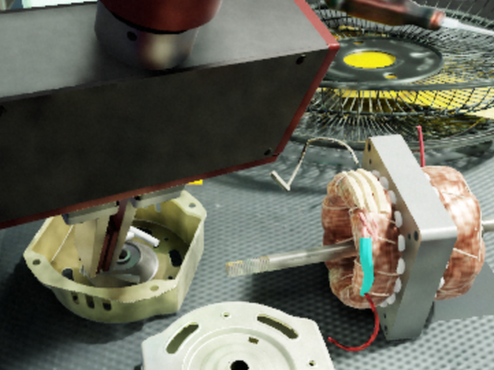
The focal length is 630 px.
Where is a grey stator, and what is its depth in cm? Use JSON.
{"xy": [430, 206], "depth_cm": 29.3}
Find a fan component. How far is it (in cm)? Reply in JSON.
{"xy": [413, 65], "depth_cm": 47.9}
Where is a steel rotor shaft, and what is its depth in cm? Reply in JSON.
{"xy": [316, 256], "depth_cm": 32.6}
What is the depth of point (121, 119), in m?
0.23
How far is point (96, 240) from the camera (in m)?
0.32
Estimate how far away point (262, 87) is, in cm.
25.7
